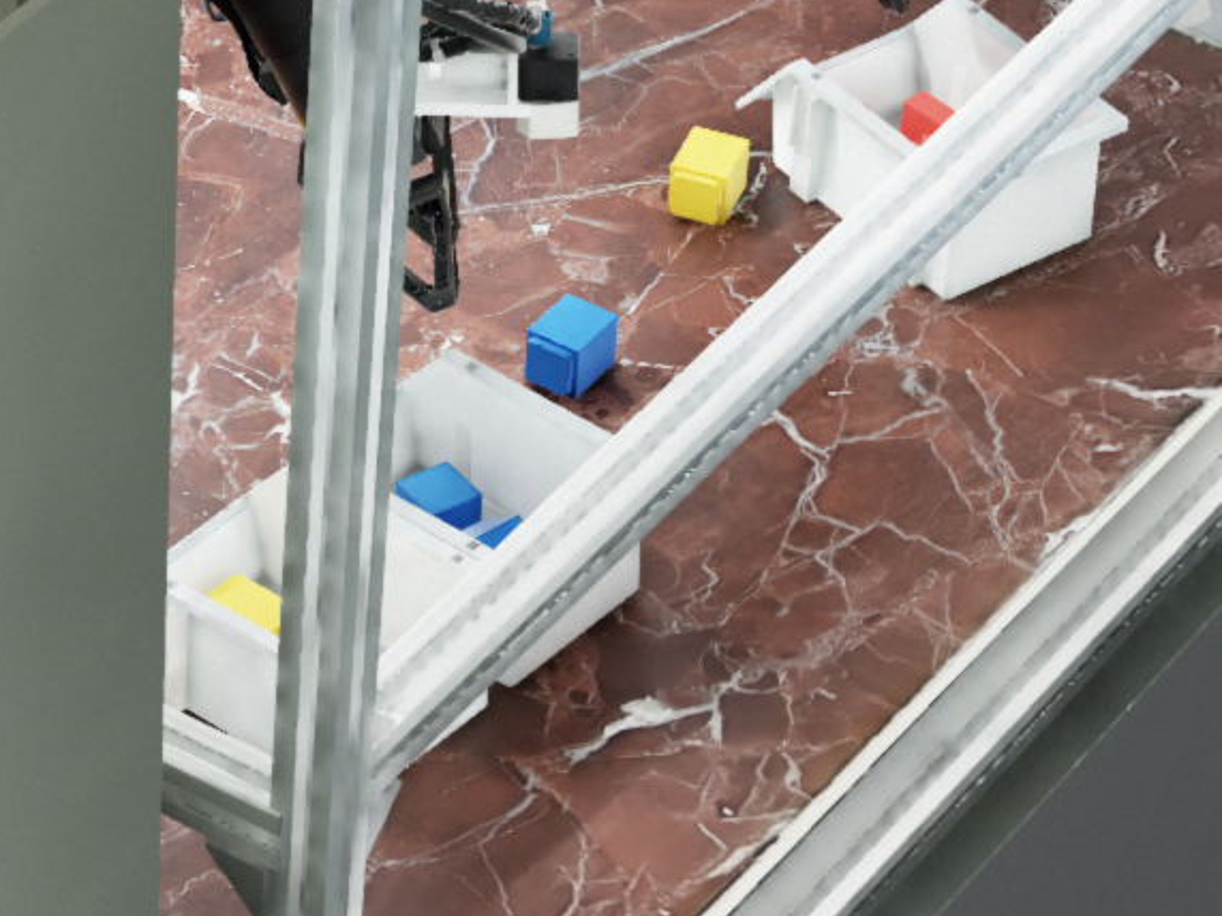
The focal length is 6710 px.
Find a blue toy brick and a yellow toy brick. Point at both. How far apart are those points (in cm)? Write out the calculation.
Blue toy brick: pixel (559, 339), depth ≈ 348.8 cm
Yellow toy brick: pixel (709, 159), depth ≈ 361.2 cm
Gap in the image plane ≈ 13.1 cm
Depth gap = 361.2 − 348.8 = 12.4 cm
Straight-line distance = √(gap in the image plane² + depth gap²) = √(13.1² + 12.4²) = 18.0 cm
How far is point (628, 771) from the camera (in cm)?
327.3
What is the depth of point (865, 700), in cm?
331.5
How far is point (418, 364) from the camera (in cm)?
352.0
